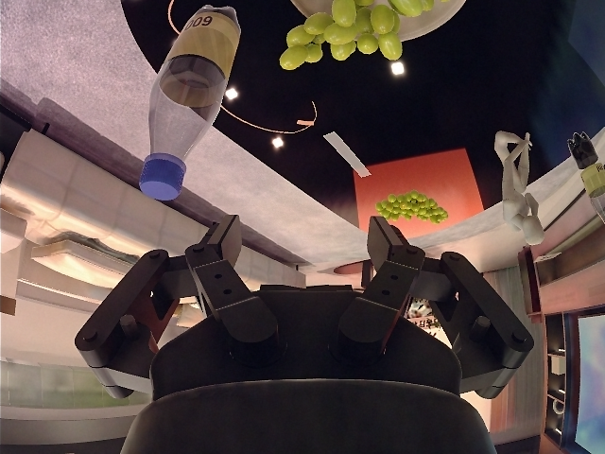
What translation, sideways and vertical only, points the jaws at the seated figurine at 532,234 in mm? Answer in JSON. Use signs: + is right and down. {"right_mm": 396, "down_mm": 98}
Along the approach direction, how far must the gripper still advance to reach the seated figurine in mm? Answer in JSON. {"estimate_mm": 188}
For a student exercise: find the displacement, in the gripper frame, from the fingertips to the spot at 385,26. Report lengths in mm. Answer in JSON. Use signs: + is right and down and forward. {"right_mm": 68, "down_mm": -141, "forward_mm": 95}
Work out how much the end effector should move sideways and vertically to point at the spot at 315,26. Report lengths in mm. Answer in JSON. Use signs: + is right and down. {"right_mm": 10, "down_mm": -144}
